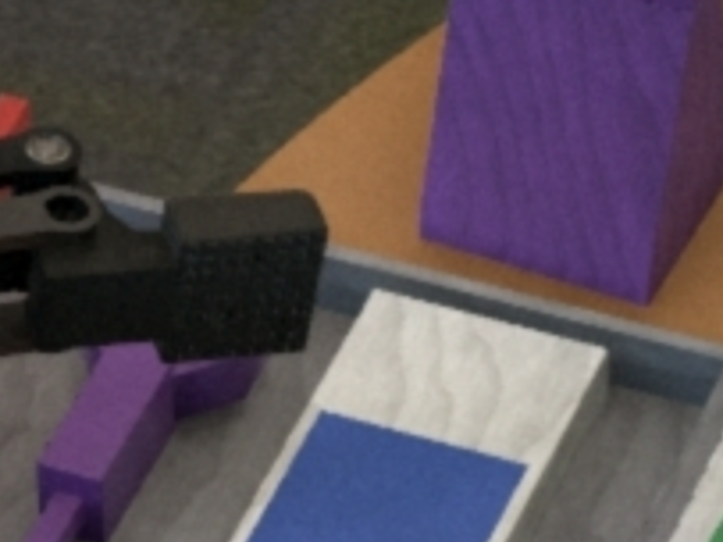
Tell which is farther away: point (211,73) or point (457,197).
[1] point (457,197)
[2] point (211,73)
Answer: [2] point (211,73)
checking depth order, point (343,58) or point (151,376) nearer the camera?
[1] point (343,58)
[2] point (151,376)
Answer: [2] point (151,376)
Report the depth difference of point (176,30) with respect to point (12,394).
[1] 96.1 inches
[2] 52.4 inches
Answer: [2] 52.4 inches
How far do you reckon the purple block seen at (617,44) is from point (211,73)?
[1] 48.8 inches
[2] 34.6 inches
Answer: [1] 48.8 inches
